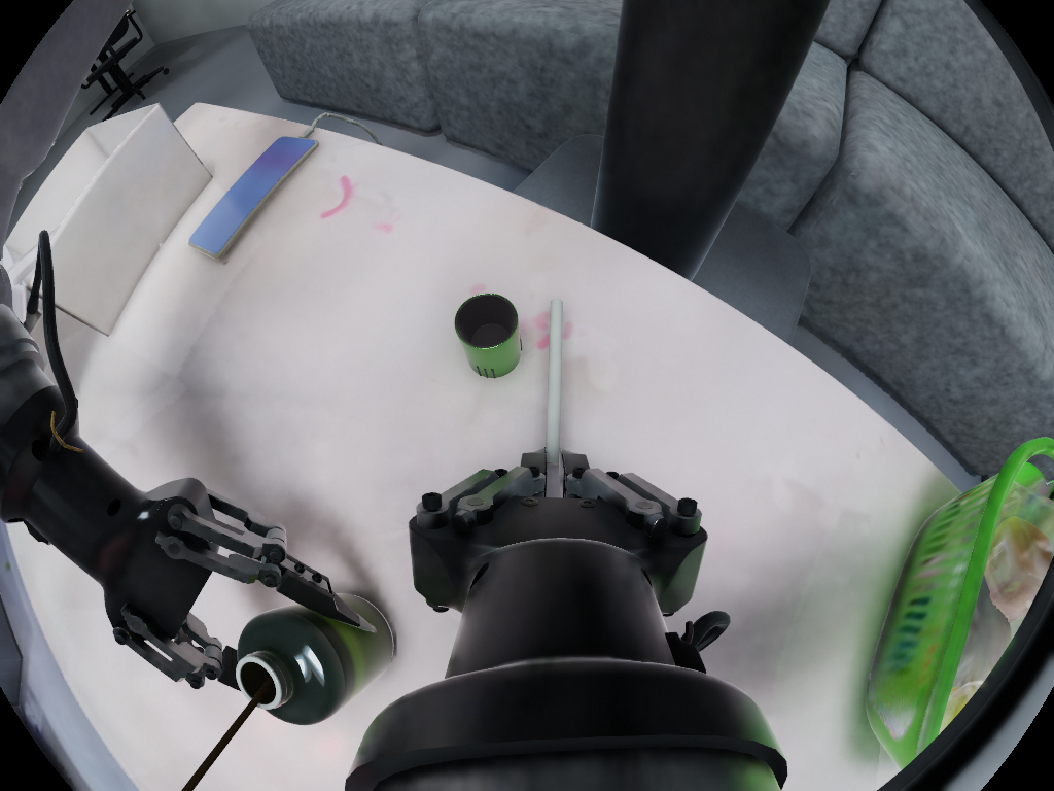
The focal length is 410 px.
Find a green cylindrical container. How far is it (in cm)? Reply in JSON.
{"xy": [479, 324], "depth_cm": 25.3}
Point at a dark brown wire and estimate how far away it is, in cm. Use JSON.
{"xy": [269, 683], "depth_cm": 12.2}
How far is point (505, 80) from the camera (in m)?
0.672
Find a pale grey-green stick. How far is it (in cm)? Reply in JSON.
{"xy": [554, 375], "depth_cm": 24.0}
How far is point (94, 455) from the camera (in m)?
0.107
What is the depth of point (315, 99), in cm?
102.9
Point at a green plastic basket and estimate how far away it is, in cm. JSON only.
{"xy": [932, 583], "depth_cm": 15.9}
